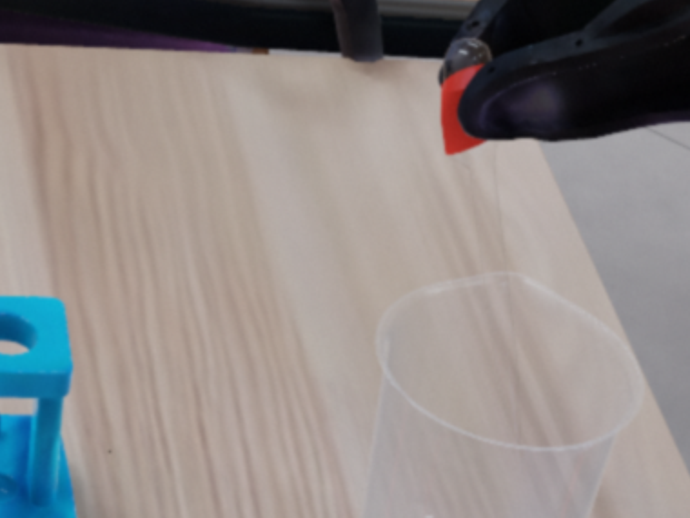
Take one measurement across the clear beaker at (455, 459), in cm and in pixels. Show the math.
Actual size ≈ 6.5 cm
Edge pixels: (374, 426), (589, 514)
Size in the image = √((589 − 374)² + (514 − 426)²) = 232 px
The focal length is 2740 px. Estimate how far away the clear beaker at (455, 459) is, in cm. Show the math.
Distance from the camera = focal length × actual size / size in the image = 2740 × 6.5 / 232 = 76.8 cm
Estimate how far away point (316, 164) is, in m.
1.009
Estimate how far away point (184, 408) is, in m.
0.886
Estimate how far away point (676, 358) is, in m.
2.214
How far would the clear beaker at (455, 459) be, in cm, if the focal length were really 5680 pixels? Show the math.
Distance from the camera = focal length × actual size / size in the image = 5680 × 6.5 / 232 = 159.1 cm
